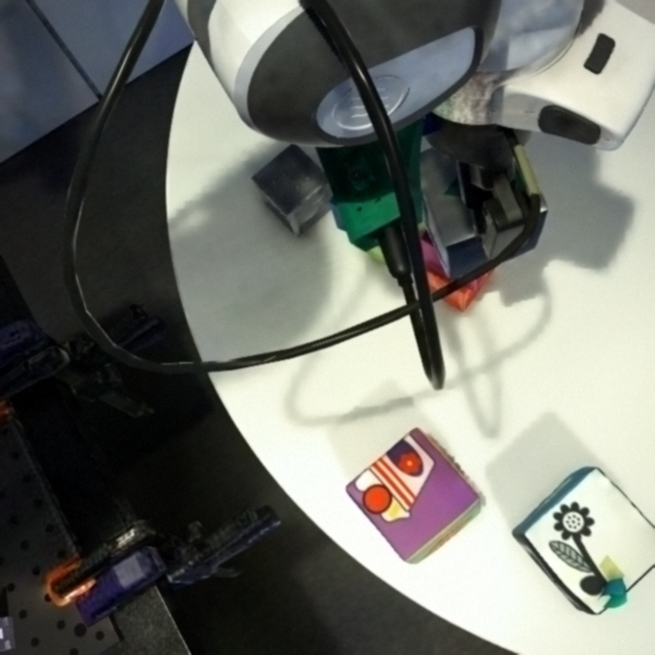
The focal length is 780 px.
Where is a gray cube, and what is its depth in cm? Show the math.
Location: (308, 201)
Edge pixels: (271, 160), (321, 218)
Size in pixels = sqrt((321 - 271)^2 + (218 - 160)^2) = 77 px
Actual size: about 7.6 cm
Distance from the camera = focal length * actual size / size in pixels = 780 * 7.6 / 77 = 77.0 cm
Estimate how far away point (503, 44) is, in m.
0.348
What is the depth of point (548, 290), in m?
0.721
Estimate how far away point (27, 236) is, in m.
1.671
